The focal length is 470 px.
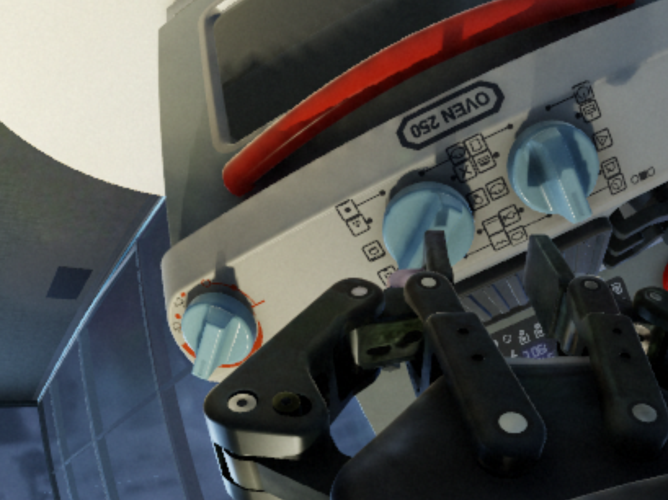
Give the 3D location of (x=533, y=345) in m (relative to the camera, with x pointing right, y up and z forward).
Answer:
(0.164, -0.080, 0.360)

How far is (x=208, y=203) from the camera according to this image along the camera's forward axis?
284 millimetres

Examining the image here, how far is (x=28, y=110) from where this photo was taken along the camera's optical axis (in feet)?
1.51

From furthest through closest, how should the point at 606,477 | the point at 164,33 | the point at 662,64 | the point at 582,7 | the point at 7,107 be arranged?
1. the point at 7,107
2. the point at 164,33
3. the point at 582,7
4. the point at 662,64
5. the point at 606,477

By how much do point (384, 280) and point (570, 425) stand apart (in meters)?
0.15

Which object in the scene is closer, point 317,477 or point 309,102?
point 317,477

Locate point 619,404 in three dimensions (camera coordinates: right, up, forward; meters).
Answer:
(0.049, -0.027, 0.068)

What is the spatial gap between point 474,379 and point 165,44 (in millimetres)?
392

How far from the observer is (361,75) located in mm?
222

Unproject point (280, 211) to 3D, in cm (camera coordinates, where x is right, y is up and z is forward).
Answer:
(-2.5, 1.8, 21.9)

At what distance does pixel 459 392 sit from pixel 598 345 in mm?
34

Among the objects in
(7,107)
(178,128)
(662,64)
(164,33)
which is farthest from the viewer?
(7,107)

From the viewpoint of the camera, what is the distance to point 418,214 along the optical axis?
0.19 meters

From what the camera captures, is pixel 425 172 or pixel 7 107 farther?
pixel 7 107

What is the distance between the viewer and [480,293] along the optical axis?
0.25 m

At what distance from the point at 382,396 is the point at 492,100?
0.29 metres

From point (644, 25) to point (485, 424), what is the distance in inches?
7.63

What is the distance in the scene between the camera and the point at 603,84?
6.55 inches

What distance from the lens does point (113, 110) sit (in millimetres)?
513

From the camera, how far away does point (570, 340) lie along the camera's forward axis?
0.396 ft

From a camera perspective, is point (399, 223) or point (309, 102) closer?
point (399, 223)

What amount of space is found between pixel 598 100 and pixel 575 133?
0.02 meters

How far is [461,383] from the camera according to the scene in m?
0.08
